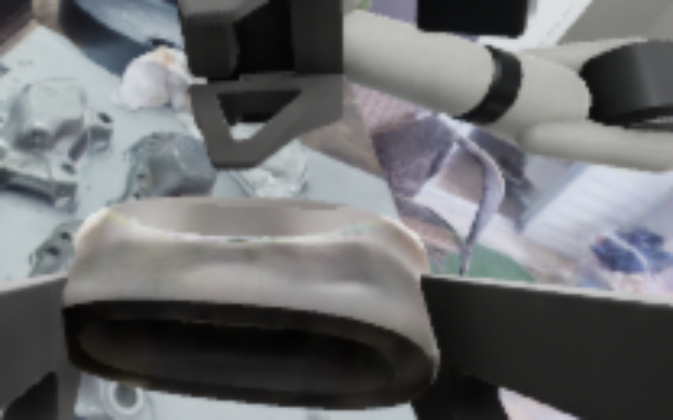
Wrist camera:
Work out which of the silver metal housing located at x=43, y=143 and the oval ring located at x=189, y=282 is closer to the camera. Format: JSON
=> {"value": "oval ring"}
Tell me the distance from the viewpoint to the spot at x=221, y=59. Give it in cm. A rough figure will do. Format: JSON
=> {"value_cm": 21}
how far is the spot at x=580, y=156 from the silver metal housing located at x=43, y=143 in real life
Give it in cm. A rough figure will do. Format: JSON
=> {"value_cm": 40}
